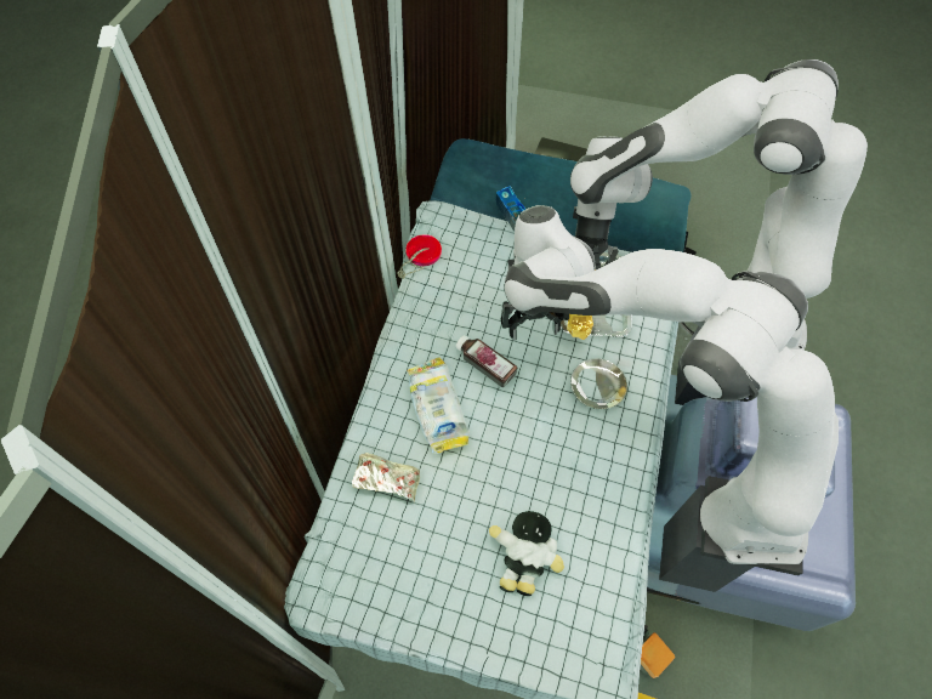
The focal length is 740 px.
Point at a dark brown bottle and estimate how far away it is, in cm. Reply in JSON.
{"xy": [495, 373], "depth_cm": 172.3}
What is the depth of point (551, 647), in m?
1.470
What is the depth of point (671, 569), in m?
1.760
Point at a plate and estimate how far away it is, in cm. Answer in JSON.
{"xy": [608, 375], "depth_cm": 176.3}
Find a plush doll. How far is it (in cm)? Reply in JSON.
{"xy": [532, 552], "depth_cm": 149.1}
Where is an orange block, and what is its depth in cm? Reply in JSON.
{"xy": [653, 661], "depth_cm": 209.4}
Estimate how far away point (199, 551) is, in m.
1.002
